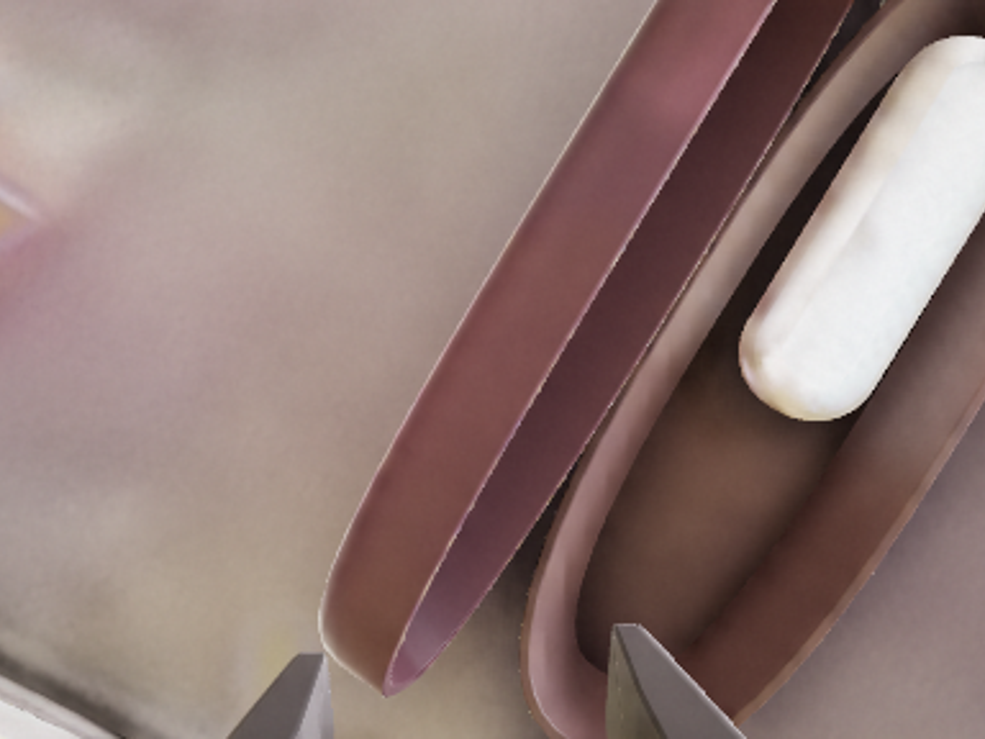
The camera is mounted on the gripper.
The in-plane displacement between the gripper axis and the spot at (404, 144) amounts to 1.2 cm to the left and 2.2 cm up.
Aligning the TCP with the spot at (6, 730) requires a shift to the left.
Seen from the wrist camera, the spot at (221, 363) is offset from the fingertips by 4.8 cm to the left.
The tool-frame vertical offset from the gripper line to the spot at (6, 730) comes out to 6.5 cm down.
Moving straight along its axis, the tool tip reaches the level of the spot at (404, 144) after 12.1 cm.
To be level with the spot at (6, 730), the gripper must still advance 5.5 cm.
